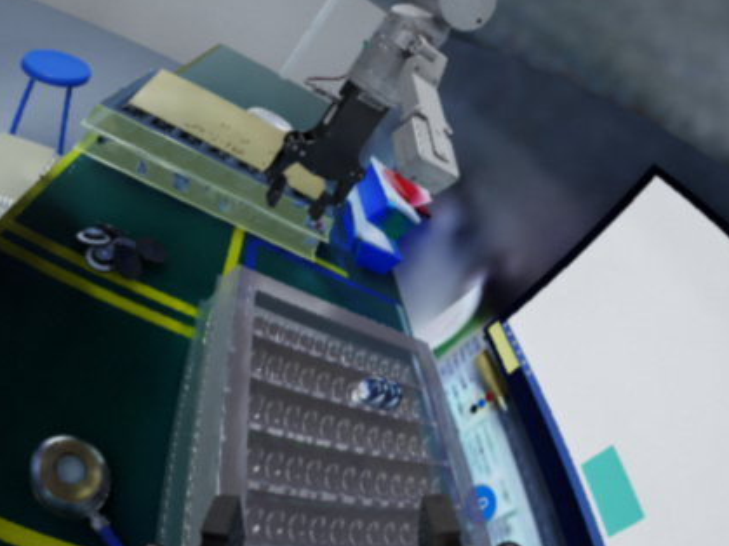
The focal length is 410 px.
Operator: Quick one: depth of the tan cardboard cover at x=190, y=98?
Robot: Around 61.1 cm
Operator: Estimate the extra distance from the camera to the monitor at x=700, y=487 compared with the metallic cylinder at x=68, y=491.
Robot: Around 3.7 cm
Operator: how far away is point x=66, y=355 from the camera in this shot
Robot: Around 27.6 cm
Operator: Say the depth of the blue box at x=387, y=216.
Robot: Around 71.3 cm
Operator: What's the depth of point x=341, y=253 in this frame?
Robot: Around 72.5 cm
Operator: What's the depth of point x=66, y=303 in this frame?
Robot: Around 30.8 cm
Operator: How far away from the viewer does point x=576, y=479 sit?
Robot: Around 31.8 cm
